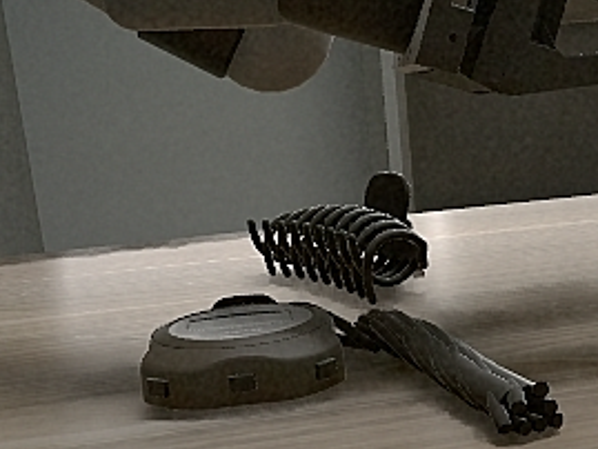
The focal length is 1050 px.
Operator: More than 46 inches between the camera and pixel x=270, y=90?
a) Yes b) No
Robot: b
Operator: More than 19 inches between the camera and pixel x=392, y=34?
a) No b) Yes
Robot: a
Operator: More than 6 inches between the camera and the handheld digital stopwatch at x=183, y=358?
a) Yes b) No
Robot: a
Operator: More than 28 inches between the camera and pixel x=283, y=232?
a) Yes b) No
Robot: b
